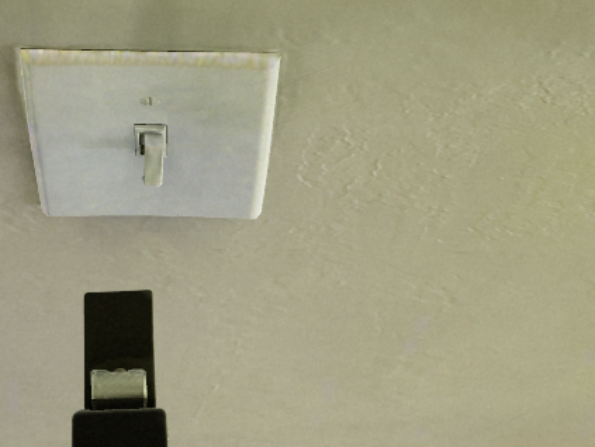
<question>How far is the light switch plate at <221, 155> from where the picture was taken (inches)? Round it. Format: JSON</question>
<answer>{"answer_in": 26}</answer>
<question>Report the point-to-point distance between the light switch toggle at <155, 165> and the light switch plate at <221, 155>. Report lengths in inches. Round it. Format: JSON</question>
<answer>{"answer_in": 1}</answer>
<question>Identify the one closer to the camera: the light switch toggle at <155, 165> or point <176, 390>. Format: JSON</question>
<answer>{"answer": "light switch toggle at <155, 165>"}</answer>
<question>From the camera, how far is point <187, 97> (inches)? Round it. Format: JSON</question>
<answer>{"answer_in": 24}</answer>
<question>From where this photo was taken, how far away is point <388, 353> (inches)? Round it. Format: JSON</question>
<answer>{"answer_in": 34}</answer>
<question>If I'm looking through this camera, how far away is point <359, 200> (inches)? Round it. Format: JSON</question>
<answer>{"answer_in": 27}</answer>
<question>What's the camera's distance to point <111, 307> (inches)? Round it. Format: JSON</question>
<answer>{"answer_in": 23}</answer>
<question>Looking at this photo, what's the depth of point <14, 72> (inches)? Round it. Format: JSON</question>
<answer>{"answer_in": 24}</answer>
